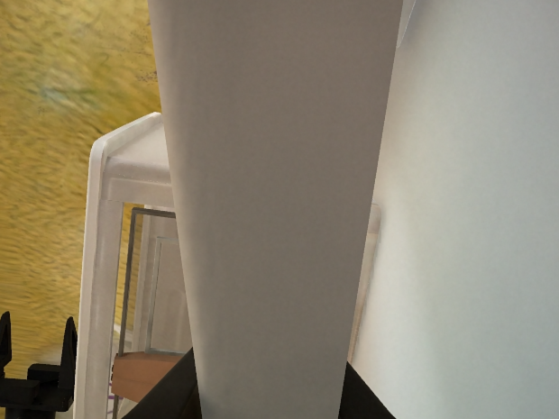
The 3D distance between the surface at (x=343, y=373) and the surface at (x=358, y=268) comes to 1.9 centimetres.
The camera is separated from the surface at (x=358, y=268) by 6.1 centimetres.
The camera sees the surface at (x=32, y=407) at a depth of 66.3 centimetres.
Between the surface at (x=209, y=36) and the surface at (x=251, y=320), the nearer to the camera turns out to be the surface at (x=209, y=36).
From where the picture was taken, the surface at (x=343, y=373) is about 7.4 centimetres away.
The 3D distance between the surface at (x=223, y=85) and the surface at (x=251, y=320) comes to 3.2 centimetres.
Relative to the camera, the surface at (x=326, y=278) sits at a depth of 6.3 centimetres.
